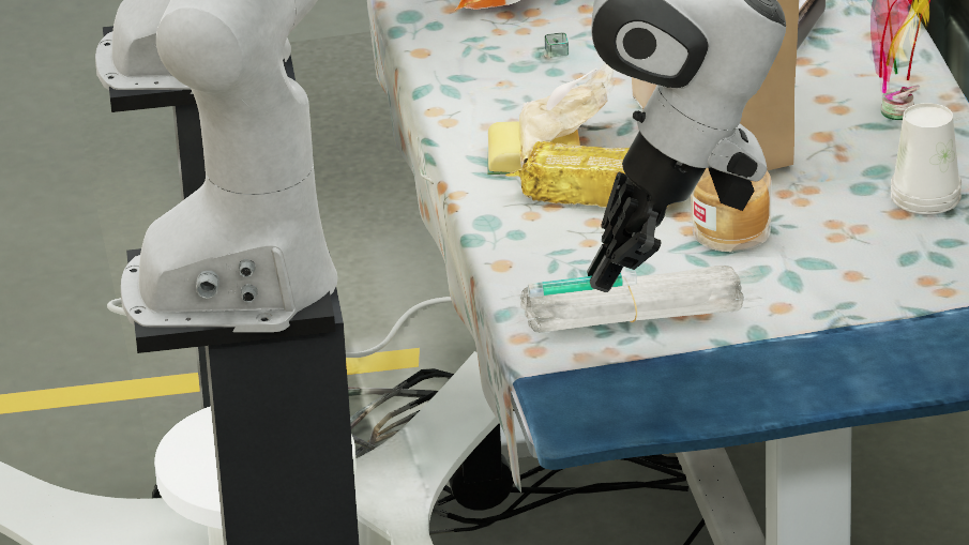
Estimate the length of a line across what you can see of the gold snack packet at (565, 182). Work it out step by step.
True size: about 6.4 cm
Edge pixels: (564, 204), (568, 145)
Size in pixels = sqrt((568 - 564)^2 + (204 - 145)^2) = 59 px
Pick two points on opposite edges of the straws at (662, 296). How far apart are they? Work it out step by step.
True size: about 25.9 cm
Edge pixels: (508, 313), (762, 285)
Size in pixels = sqrt((762 - 508)^2 + (313 - 285)^2) = 256 px
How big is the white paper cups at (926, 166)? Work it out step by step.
True size: about 10.5 cm
Edge pixels: (926, 103), (926, 201)
Size in pixels = 201 - 103 = 98 px
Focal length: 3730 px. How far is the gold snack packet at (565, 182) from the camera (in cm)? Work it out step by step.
Distance from the camera = focal length * true size / size in pixels = 3730 * 6.4 / 59 = 404.6 cm
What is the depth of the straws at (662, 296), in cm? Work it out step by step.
Distance from the camera = focal length * true size / size in pixels = 3730 * 25.9 / 256 = 377.4 cm
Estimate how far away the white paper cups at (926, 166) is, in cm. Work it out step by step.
Distance from the camera = focal length * true size / size in pixels = 3730 * 10.5 / 98 = 399.6 cm
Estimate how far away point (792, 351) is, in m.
3.735
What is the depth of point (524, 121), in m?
4.056
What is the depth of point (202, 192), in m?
3.811
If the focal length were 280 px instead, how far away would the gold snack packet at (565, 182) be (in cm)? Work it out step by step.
Distance from the camera = focal length * true size / size in pixels = 280 * 6.4 / 59 = 30.4 cm
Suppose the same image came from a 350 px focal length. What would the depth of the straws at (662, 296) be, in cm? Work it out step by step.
Distance from the camera = focal length * true size / size in pixels = 350 * 25.9 / 256 = 35.4 cm
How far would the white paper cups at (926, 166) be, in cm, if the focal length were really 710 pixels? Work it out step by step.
Distance from the camera = focal length * true size / size in pixels = 710 * 10.5 / 98 = 76.1 cm
